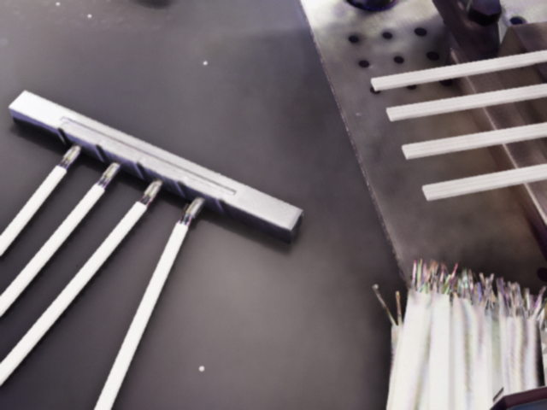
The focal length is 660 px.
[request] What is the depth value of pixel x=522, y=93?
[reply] Around 38.2 centimetres.
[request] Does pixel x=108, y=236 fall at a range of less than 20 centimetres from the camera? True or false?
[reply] False.
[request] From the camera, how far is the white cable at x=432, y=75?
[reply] Around 38.8 centimetres.
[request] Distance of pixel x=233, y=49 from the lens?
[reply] Around 46.5 centimetres.
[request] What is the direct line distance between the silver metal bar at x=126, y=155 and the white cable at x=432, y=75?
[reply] Around 18.5 centimetres.
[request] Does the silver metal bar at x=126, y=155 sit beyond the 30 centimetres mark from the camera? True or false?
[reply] True.
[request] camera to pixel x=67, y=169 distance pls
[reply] Around 38.7 centimetres.
